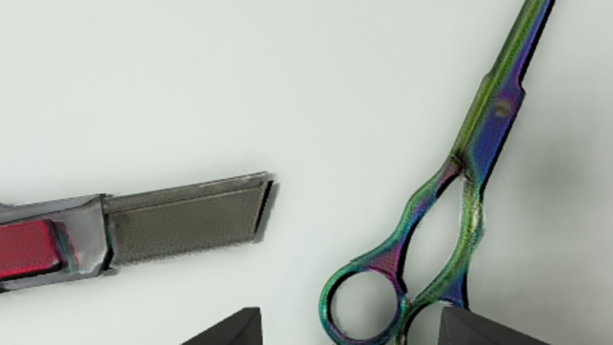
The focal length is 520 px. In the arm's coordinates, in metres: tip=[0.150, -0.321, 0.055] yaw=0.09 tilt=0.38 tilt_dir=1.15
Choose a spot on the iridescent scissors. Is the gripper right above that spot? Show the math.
Iridescent scissors: pixel (483, 130)
Going straight down, the gripper lands at: (293, 273)
Error right in the image ≈ 0.062 m
Error up in the image ≈ 0.046 m
Image right, in the arm's axes = (cos(yaw), sin(yaw)) = (cos(0.09), sin(0.09)) = (0.996, 0.090)
Image up, in the arm's axes = (-sin(yaw), cos(yaw)) = (-0.090, 0.996)
Move = error right × image right + error up × image up = 0.062 × (0.996, 0.090) + 0.046 × (-0.090, 0.996) = (0.058, 0.051) m
New position = tip + move = (0.150, -0.321) + (0.058, 0.051) = (0.208, -0.270) m
Length of the move = √(0.058² + 0.051²) = 0.077 m
Lined up (within 0.02 m)? 0.077 ≥ 0.02, so no
